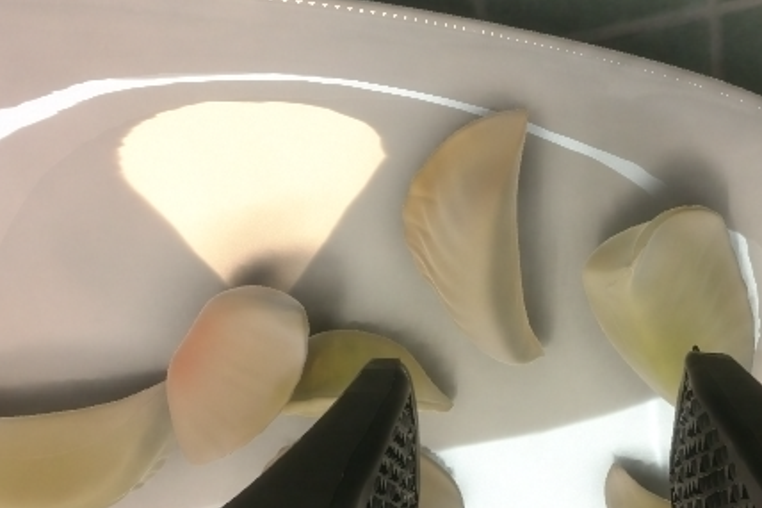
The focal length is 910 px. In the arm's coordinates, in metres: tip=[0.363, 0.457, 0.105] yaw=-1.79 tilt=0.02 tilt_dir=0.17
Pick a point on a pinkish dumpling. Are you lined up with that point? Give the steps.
Pinkish dumpling: pixel (267, 348)
Spot straight below the gripper: (533, 182)
Error right in the image ≈ -0.058 m
Error up in the image ≈ -0.029 m
Image right, in the arm's axes = (cos(yaw), sin(yaw)) = (cos(-1.79), sin(-1.79)) = (-0.217, -0.976)
Image up, in the arm's axes = (-sin(yaw), cos(yaw)) = (0.976, -0.217)
Move = error right × image right + error up × image up = -0.058 × (-0.217, -0.976) + (-0.029) × (0.976, -0.217) = (-0.016, 0.063) m
Goal = tip + move = (0.363, 0.457) + (-0.016, 0.063) = (0.347, 0.520) m
Distance to move = √((-0.016)² + 0.063²) = 0.065 m
Lined up (within 0.02 m)? 0.065 ≥ 0.02, so no
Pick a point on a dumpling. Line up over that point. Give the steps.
Dumpling: pixel (476, 291)
Spot straight below the gripper: (533, 182)
Error right in the image ≈ -0.012 m
Error up in the image ≈ -0.012 m
Image right, in the arm's axes = (cos(yaw), sin(yaw)) = (cos(-1.79), sin(-1.79)) = (-0.217, -0.976)
Image up, in the arm's axes = (-sin(yaw), cos(yaw)) = (0.976, -0.217)
Move = error right × image right + error up × image up = -0.012 × (-0.217, -0.976) + (-0.012) × (0.976, -0.217) = (-0.009, 0.014) m
Goal = tip + move = (0.363, 0.457) + (-0.009, 0.014) = (0.354, 0.471) m
Distance to move = √((-0.009)² + 0.014²) = 0.017 m
Lined up before the move (within 0.02 m)? 0.017 < 0.02, so yes
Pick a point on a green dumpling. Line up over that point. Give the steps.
Green dumpling: pixel (697, 286)
Spot straight below the gripper: (533, 182)
Error right in the image ≈ 0.035 m
Error up in the image ≈ -0.017 m
Image right, in the arm's axes = (cos(yaw), sin(yaw)) = (cos(-1.79), sin(-1.79)) = (-0.217, -0.976)
Image up, in the arm's axes = (-sin(yaw), cos(yaw)) = (0.976, -0.217)
Move = error right × image right + error up × image up = 0.035 × (-0.217, -0.976) + (-0.017) × (0.976, -0.217) = (-0.024, -0.030) m
Goal = tip + move = (0.363, 0.457) + (-0.024, -0.030) = (0.339, 0.427) m
Distance to move = √((-0.024)² + (-0.030)²) = 0.038 m
Lined up before the move (within 0.02 m)? 0.038 ≥ 0.02, so no
